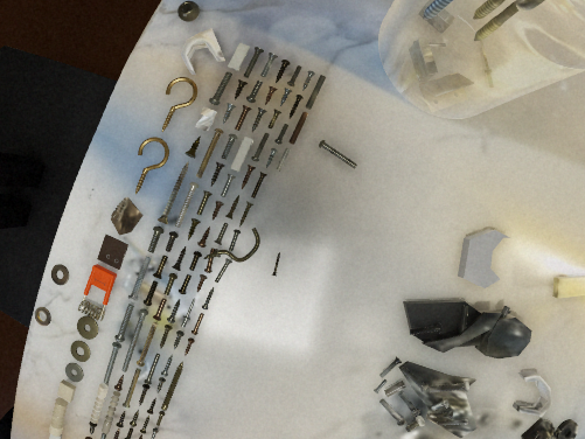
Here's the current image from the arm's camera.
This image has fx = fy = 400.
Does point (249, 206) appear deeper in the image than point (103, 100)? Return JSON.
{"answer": false}

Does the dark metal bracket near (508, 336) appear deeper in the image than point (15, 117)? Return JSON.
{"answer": false}

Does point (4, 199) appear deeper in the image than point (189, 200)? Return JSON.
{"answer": true}

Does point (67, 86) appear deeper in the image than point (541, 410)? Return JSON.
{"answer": true}

